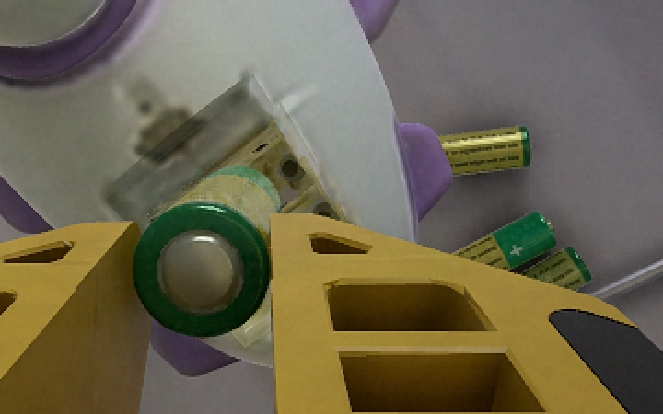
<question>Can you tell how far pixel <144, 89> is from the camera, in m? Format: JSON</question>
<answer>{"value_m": 0.139}</answer>
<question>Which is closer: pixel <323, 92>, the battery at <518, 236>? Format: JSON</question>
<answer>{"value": "pixel <323, 92>"}</answer>
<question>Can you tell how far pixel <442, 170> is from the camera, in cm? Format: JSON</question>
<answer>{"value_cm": 17.0}</answer>
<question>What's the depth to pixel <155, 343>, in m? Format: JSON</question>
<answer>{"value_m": 0.177}</answer>
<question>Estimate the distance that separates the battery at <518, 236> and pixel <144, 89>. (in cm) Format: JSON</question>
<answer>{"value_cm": 15.6}</answer>
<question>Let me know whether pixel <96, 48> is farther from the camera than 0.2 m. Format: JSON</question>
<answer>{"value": false}</answer>
